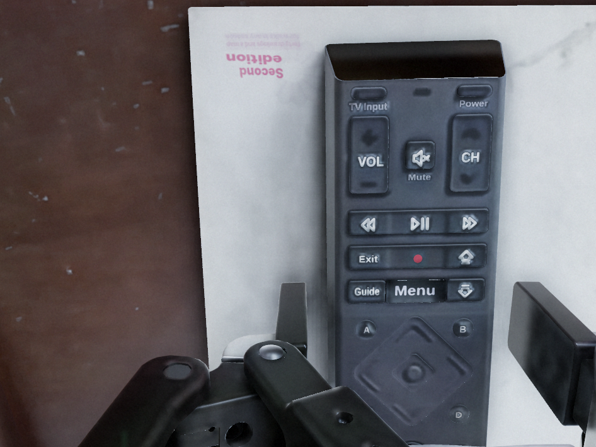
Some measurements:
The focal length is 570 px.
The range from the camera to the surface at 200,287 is 0.176 meters.
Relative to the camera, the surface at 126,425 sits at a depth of 0.094 meters.
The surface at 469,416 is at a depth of 0.158 meters.
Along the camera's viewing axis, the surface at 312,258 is 0.165 meters out.
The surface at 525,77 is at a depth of 0.151 meters.
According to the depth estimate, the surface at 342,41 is 0.148 meters from the camera.
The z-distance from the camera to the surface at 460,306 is 0.151 meters.
